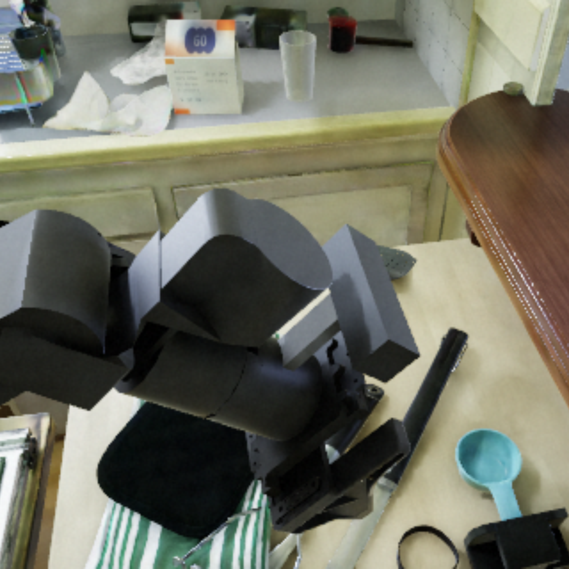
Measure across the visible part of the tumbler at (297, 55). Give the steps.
True size: about 14.2 cm
Endpoints: (297, 30), (297, 102)
Size in the image = 102 - 30 = 72 px
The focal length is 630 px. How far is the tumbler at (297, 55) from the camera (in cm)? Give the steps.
Depth = focal length * true size / size in the image = 630 * 14.2 / 72 = 124.2 cm
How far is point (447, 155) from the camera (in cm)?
91.7
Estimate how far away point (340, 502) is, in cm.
39.9
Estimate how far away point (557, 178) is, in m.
0.86
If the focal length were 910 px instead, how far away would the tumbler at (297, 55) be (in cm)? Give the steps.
Depth = focal length * true size / size in the image = 910 * 14.2 / 72 = 179.5 cm
